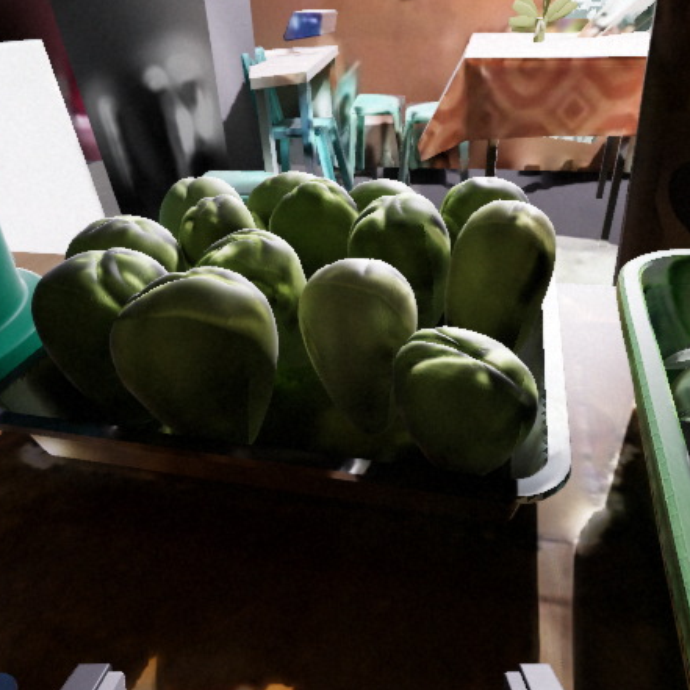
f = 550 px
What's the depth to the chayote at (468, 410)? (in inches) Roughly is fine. About 9 in
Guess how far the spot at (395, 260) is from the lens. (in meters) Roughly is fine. About 0.35 m
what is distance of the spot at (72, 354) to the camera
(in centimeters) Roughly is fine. About 29 cm
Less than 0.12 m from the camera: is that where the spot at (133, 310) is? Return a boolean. False
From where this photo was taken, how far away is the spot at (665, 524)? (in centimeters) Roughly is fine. About 17 cm
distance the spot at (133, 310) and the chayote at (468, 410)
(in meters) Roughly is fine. About 0.16 m
